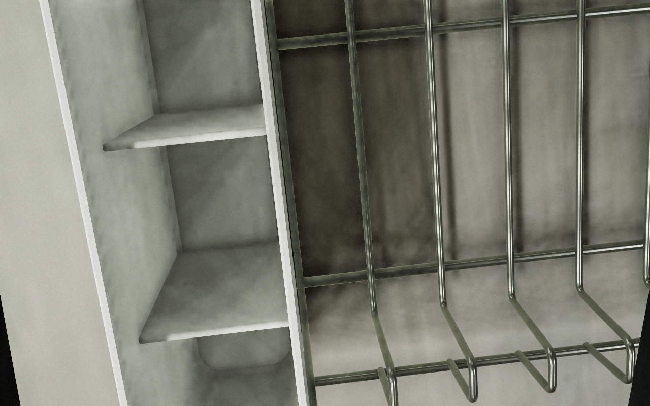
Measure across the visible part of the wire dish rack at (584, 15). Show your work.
Actual span ≈ 12.4 cm
Edge pixels: (457, 21), (457, 382)
Apparent span = 382 - 21 = 361 px
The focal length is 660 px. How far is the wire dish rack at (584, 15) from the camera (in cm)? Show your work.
Distance = focal length × actual span / apparent span = 660 × 12.4 / 361 = 22.7 cm
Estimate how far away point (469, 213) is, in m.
0.251
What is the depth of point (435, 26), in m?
0.219
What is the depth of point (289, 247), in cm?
15.0
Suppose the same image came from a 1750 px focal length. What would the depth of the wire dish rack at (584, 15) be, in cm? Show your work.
Distance = focal length × actual span / apparent span = 1750 × 12.4 / 361 = 60.1 cm
